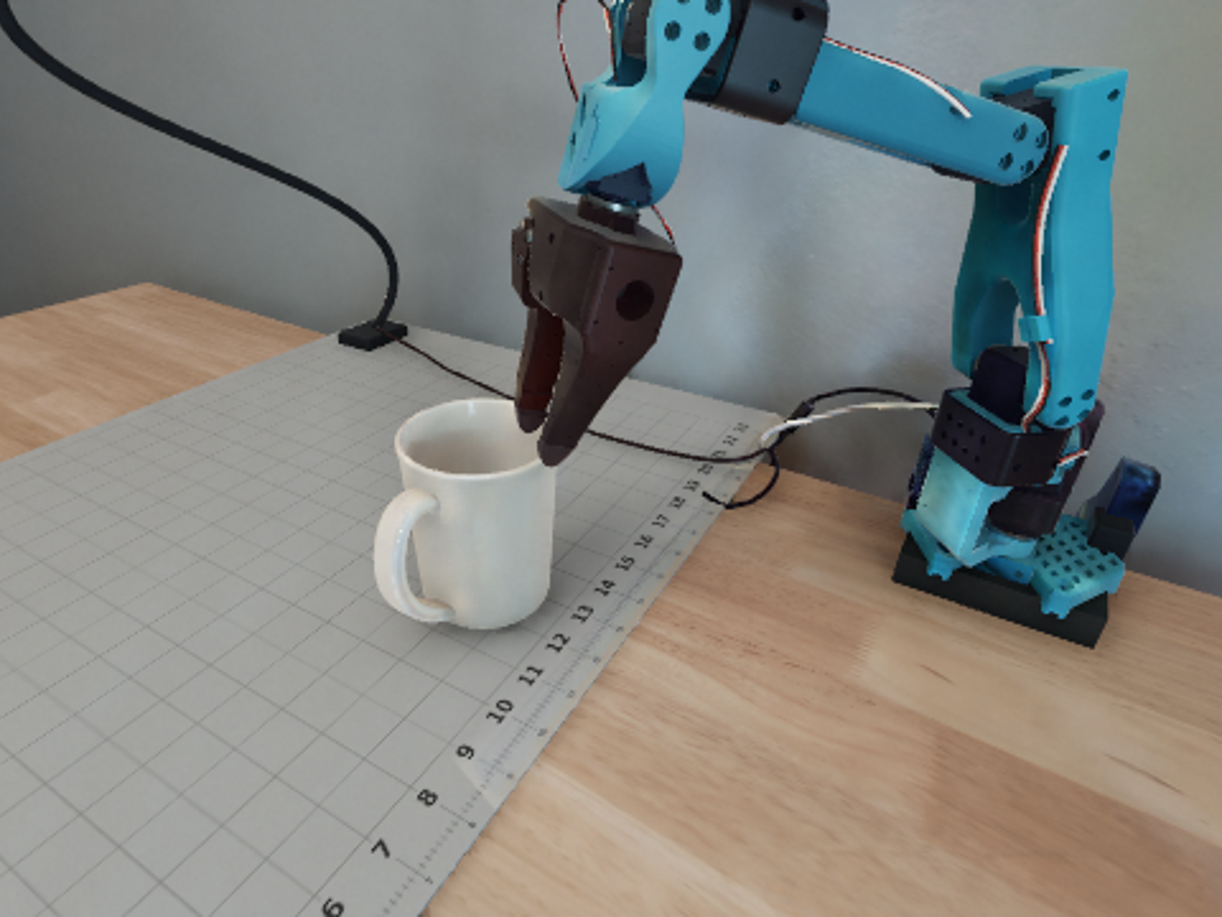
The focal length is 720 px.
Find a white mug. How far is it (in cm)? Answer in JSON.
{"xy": [472, 480], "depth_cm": 31.7}
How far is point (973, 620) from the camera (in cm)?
39.0
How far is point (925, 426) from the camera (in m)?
0.555
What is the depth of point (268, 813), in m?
0.284
